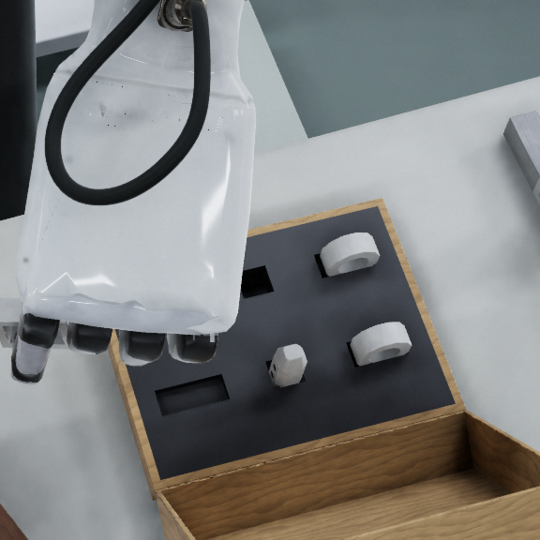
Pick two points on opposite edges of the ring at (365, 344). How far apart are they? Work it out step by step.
True span ~ 2.6 cm
Edge pixels: (352, 349), (407, 335)
Span in pixels = sqrt((407 - 352)**2 + (349 - 335)**2) = 57 px
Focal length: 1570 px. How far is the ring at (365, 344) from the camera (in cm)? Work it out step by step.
Depth = focal length * true span / span in pixels = 1570 * 2.6 / 57 = 71.6 cm
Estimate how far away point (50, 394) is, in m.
0.749
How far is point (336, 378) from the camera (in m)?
0.737
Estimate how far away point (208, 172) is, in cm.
54.8
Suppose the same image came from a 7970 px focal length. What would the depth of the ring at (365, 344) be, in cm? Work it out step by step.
Depth = focal length * true span / span in pixels = 7970 * 2.6 / 57 = 363.5 cm
